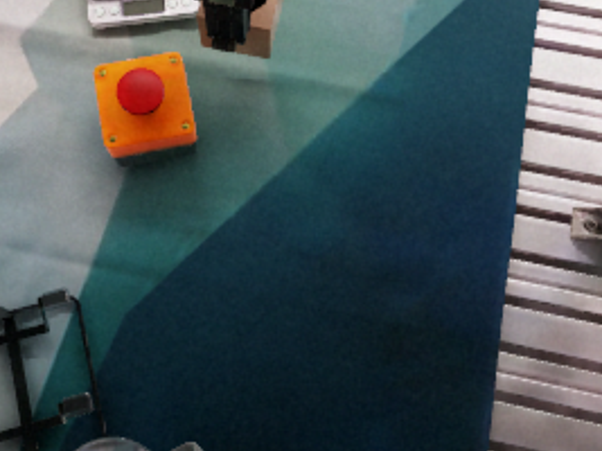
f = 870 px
lens-to-black cup rack at pixel x=77, y=407 distance ... 590 mm
line length the black cup rack at pixel x=77, y=407 to the orange box at pixel x=129, y=113 ... 252 mm
the point at x=567, y=201 camera range ... 788 mm
line length the point at x=50, y=84 to the point at x=594, y=89 ... 499 mm
camera range to the orange box at pixel x=129, y=113 ... 717 mm
the point at x=594, y=89 camera depth ... 811 mm
